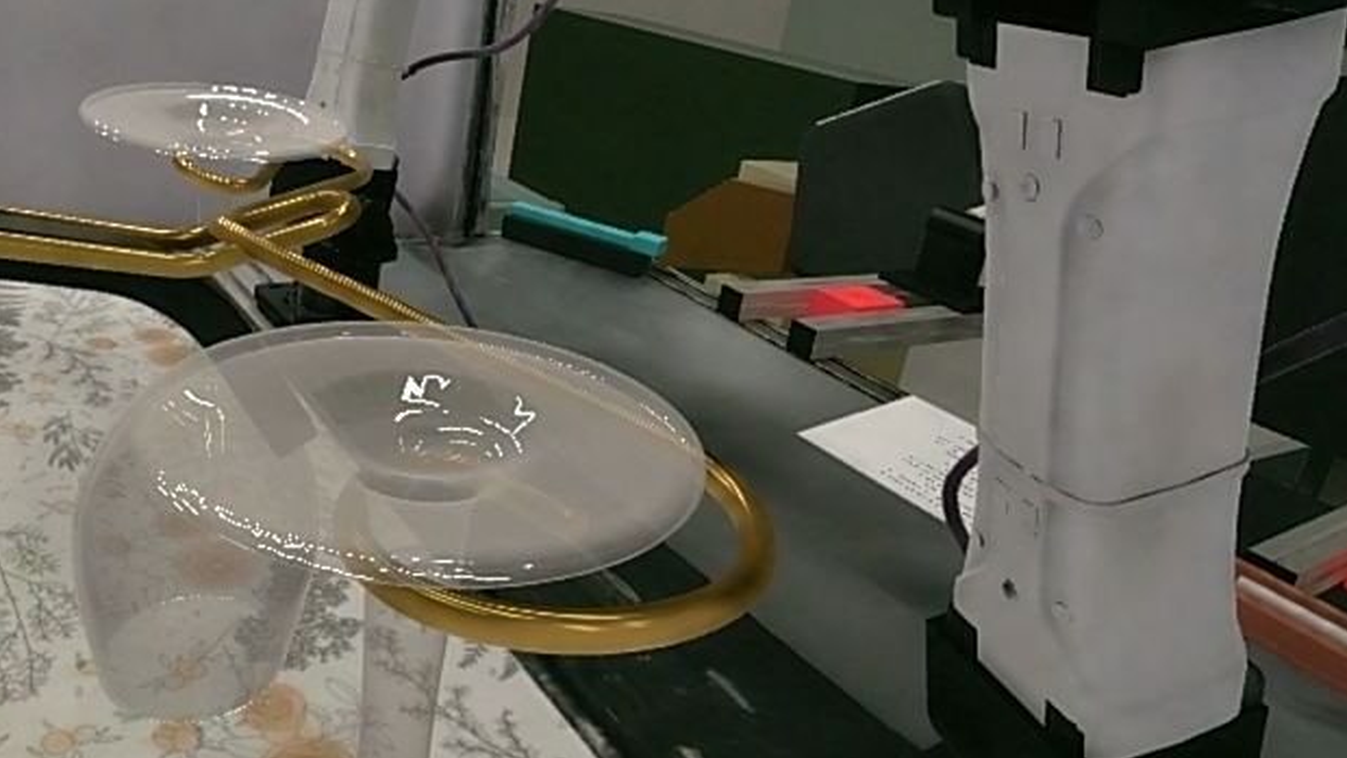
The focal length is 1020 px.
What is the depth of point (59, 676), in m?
0.43
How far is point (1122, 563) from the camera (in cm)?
25.7
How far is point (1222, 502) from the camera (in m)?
0.26
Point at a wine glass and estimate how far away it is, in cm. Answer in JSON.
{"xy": [398, 424], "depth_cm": 12.6}
